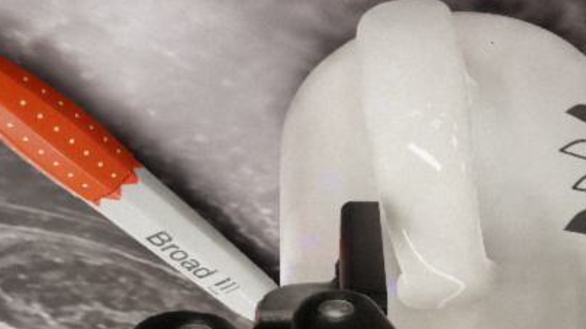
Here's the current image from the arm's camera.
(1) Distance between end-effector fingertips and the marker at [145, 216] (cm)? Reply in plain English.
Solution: From the end effector fingertips to the marker at [145, 216] it is 14.5 cm.
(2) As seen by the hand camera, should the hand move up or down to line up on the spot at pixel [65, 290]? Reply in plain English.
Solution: Per the wrist feed, pointing the jaws at the spot at pixel [65, 290] needs a move down.
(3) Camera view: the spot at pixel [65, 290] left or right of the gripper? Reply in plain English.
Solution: The lateral correction needed for the spot at pixel [65, 290] is to the left.
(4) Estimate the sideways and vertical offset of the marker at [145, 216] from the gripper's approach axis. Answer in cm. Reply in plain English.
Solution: The sideways and vertical offset from the gripper's axis to the marker at [145, 216] is 9.6 cm to the left and 3.8 cm down.
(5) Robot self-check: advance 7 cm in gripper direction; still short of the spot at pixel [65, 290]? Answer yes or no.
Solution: Yes.
